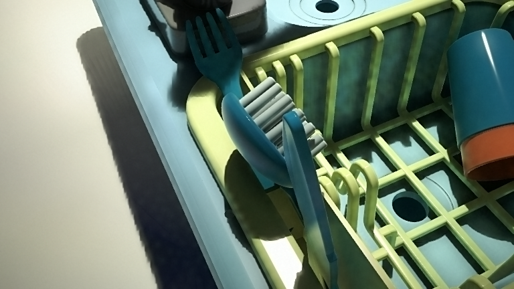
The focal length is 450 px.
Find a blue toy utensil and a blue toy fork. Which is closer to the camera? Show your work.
Blue toy utensil: at (321, 245), depth ≈ 12.0 cm
Blue toy fork: at (219, 69), depth ≈ 19.5 cm
Compare the depths: 12.0 < 19.5
Closer to the camera: blue toy utensil
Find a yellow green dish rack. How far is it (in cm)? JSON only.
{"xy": [351, 275], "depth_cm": 15.7}
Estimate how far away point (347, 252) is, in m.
0.153
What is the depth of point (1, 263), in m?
0.258
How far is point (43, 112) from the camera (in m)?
0.336
